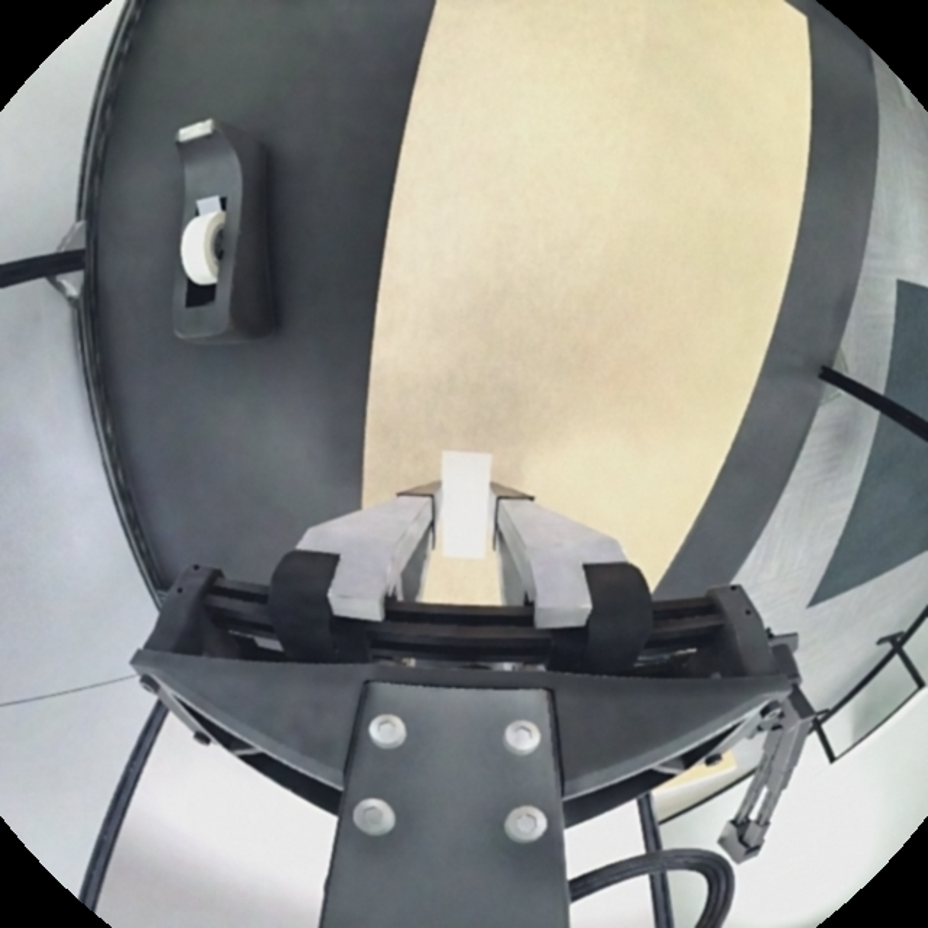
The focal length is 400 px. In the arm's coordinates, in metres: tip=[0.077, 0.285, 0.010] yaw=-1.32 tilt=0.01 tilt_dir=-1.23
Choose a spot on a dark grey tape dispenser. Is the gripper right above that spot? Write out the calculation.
Dark grey tape dispenser: pixel (241, 270)
Going straight down, the gripper lands at: (467, 461)
Offset right in the image ≈ -0.152 m
Offset up in the image ≈ 0.096 m
Image right, in the arm's axes = (cos(yaw), sin(yaw)) = (cos(-1.32), sin(-1.32)) = (0.248, -0.969)
Image up, in the arm's axes = (-sin(yaw), cos(yaw)) = (0.969, 0.248)
Move = offset right * image right + offset up * image up = -0.152 * (0.248, -0.969) + 0.096 * (0.969, 0.248) = (0.055, 0.171) m
Goal = tip + move = (0.077, 0.285) + (0.055, 0.171) = (0.132, 0.456) m
Distance to move = sqrt(0.055^2 + 0.171^2) = 0.180 m
Lined up (within 0.02 m)? 0.180 >= 0.02, so no
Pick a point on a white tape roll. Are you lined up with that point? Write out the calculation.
White tape roll: pixel (210, 231)
Going straight down, the gripper lands at: (467, 461)
Offset right in the image ≈ -0.166 m
Offset up in the image ≈ 0.125 m
Image right, in the arm's axes = (cos(yaw), sin(yaw)) = (cos(-1.32), sin(-1.32)) = (0.248, -0.969)
Image up, in the arm's axes = (-sin(yaw), cos(yaw)) = (0.969, 0.248)
Move = offset right * image right + offset up * image up = -0.166 * (0.248, -0.969) + 0.125 * (0.969, 0.248) = (0.080, 0.192) m
Goal = tip + move = (0.077, 0.285) + (0.080, 0.192) = (0.157, 0.477) m
Distance to move = sqrt(0.080^2 + 0.192^2) = 0.208 m
Lined up (within 0.02 m)? 0.208 >= 0.02, so no
